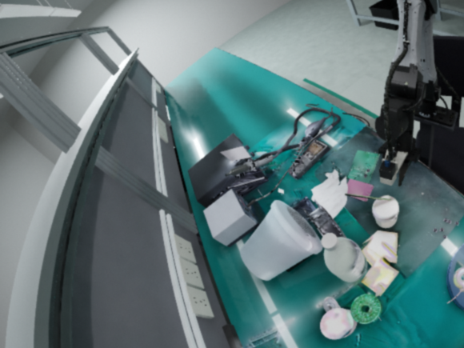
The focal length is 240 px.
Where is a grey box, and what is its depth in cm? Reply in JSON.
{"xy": [227, 222], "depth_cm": 69.0}
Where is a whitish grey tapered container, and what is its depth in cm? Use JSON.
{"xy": [267, 261], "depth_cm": 53.2}
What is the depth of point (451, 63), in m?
0.710
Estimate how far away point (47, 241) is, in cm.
21.2
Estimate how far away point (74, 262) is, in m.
0.268
